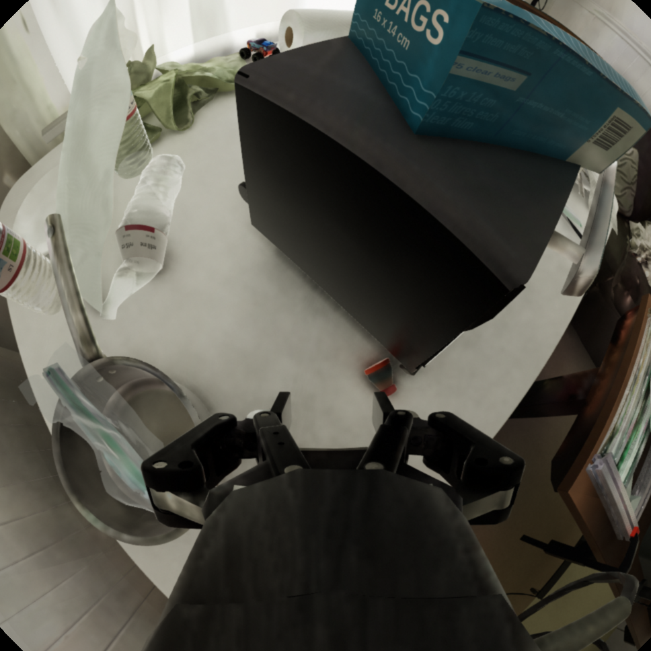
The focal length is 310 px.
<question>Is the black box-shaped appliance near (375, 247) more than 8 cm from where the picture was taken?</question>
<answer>Yes</answer>
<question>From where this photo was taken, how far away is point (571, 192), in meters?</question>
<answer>0.452</answer>
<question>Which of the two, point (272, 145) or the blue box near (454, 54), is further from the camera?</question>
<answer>point (272, 145)</answer>
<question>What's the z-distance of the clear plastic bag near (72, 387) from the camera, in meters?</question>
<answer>0.160</answer>
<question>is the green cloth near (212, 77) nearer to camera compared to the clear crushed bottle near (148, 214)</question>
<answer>No</answer>
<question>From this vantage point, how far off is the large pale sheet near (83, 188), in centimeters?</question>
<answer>22.2</answer>
